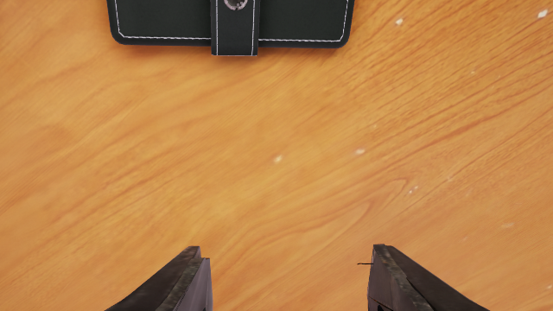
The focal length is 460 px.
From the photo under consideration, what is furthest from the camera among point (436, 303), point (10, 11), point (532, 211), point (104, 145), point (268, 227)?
point (532, 211)

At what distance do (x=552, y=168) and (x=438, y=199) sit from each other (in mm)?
74

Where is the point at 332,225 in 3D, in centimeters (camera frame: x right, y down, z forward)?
(3.5, 4.4, 29.4)

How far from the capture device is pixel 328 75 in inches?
9.42

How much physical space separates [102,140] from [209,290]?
6.35 inches

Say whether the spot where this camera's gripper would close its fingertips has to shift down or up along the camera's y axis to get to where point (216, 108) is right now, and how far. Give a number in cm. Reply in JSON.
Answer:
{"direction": "up", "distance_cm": 5.2}

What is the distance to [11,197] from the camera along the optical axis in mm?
254

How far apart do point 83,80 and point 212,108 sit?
6.4 cm

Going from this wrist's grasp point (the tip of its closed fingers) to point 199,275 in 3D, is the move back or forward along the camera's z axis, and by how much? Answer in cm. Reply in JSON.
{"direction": "back", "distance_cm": 2.0}

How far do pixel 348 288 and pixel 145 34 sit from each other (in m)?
0.221

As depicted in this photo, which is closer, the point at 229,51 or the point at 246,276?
the point at 229,51

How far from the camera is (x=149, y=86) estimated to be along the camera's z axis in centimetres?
23.0

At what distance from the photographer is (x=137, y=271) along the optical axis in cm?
29.4

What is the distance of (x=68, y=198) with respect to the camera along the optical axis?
0.259 meters

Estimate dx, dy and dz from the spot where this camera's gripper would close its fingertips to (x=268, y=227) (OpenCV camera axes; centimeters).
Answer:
(-0.8, 1.8, 17.7)

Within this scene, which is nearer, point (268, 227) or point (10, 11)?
point (10, 11)

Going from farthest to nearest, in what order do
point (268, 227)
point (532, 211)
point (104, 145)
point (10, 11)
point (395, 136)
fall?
point (532, 211) → point (268, 227) → point (395, 136) → point (104, 145) → point (10, 11)

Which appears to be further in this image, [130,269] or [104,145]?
[130,269]

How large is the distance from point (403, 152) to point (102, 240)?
186mm

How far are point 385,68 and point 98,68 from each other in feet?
0.472

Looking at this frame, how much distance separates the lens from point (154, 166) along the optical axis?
0.255m

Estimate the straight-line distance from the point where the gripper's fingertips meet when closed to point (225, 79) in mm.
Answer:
141

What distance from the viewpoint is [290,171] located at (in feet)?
0.880

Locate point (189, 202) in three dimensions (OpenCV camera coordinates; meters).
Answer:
(-0.051, 0.028, 0.271)

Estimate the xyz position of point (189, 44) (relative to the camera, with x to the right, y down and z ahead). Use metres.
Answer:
(-0.039, -0.049, 0.206)

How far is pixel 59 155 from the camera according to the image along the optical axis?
0.244 m

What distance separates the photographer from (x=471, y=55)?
244mm
